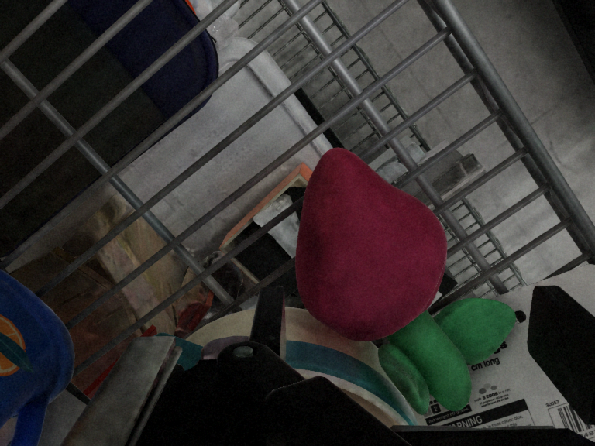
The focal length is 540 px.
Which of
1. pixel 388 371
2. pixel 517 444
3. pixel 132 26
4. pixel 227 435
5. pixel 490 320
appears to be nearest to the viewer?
pixel 517 444

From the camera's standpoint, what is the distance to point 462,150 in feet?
3.196

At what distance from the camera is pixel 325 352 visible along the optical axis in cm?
20.5

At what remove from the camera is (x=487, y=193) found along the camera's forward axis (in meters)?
1.003

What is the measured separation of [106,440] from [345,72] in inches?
6.70

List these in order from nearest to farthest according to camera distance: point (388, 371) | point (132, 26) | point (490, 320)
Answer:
point (388, 371)
point (490, 320)
point (132, 26)

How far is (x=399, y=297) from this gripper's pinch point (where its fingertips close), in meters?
0.028

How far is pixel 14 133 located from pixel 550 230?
0.553 m

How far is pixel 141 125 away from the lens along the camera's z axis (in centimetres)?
57.9

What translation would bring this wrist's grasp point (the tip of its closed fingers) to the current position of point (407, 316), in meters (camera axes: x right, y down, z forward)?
(0.009, 0.009, 0.034)

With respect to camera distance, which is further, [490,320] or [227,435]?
[490,320]

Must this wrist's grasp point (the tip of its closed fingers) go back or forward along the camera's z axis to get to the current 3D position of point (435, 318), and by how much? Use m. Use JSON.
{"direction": "forward", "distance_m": 0.068}

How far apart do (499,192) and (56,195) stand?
0.756 meters

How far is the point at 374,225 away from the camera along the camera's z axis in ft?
0.635

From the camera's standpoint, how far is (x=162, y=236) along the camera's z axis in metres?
0.241

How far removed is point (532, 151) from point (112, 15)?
46.9 cm

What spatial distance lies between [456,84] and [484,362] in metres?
0.124

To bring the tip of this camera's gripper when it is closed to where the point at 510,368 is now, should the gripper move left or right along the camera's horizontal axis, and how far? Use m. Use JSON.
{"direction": "right", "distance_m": 0.063}

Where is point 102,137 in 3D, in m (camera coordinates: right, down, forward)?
(-0.211, -0.093, 0.585)

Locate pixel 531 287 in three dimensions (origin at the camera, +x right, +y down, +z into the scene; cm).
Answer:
(10.6, 2.9, 24.5)

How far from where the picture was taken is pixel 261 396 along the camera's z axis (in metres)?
0.101

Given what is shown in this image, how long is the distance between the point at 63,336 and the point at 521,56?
900mm

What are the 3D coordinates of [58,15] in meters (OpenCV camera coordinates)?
(-0.240, -0.208, 0.542)

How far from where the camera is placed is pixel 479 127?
0.222 m

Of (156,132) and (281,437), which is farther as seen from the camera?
(156,132)

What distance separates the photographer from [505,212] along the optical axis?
236 mm

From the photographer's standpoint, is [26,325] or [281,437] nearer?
[281,437]
